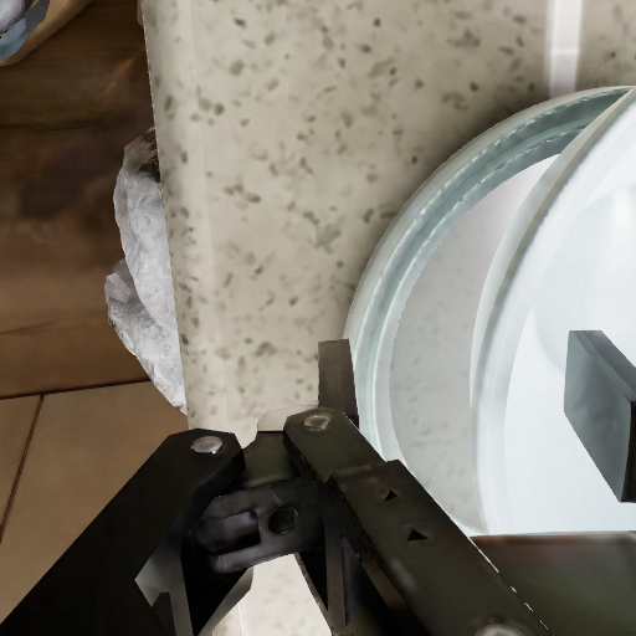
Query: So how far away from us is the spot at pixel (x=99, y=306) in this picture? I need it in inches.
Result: approximately 41.9 in
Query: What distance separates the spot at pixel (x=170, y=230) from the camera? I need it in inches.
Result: approximately 8.6 in
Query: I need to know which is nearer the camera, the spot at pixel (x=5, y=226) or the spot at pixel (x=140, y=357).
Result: the spot at pixel (x=140, y=357)
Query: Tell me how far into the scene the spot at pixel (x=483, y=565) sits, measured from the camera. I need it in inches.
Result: approximately 3.2 in
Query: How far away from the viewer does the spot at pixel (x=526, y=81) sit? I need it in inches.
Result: approximately 8.7 in
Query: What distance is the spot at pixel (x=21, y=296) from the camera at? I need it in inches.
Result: approximately 40.8 in
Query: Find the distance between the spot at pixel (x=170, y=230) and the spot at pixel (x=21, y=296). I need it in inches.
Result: approximately 35.4 in
